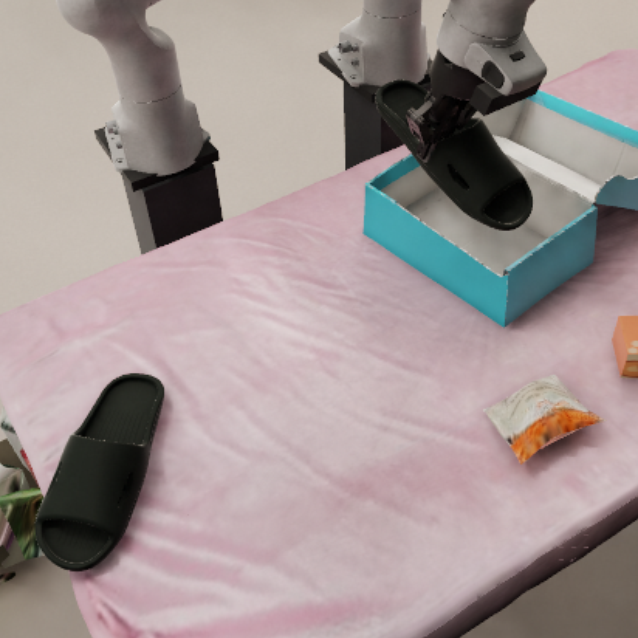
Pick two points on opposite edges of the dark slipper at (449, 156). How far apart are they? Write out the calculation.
Physical size: about 9.8 cm
Edge pixels: (427, 174), (487, 127)
Size in the image = sqrt((487 - 427)^2 + (174 - 127)^2) = 76 px
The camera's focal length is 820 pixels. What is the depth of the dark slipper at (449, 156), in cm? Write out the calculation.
Depth = focal length * physical size / size in the image = 820 * 9.8 / 76 = 105.7 cm
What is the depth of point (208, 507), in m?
0.962
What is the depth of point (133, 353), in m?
1.155
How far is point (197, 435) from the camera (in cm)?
103.9
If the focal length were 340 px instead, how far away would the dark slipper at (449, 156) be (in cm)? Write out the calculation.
Depth = focal length * physical size / size in the image = 340 * 9.8 / 76 = 43.8 cm
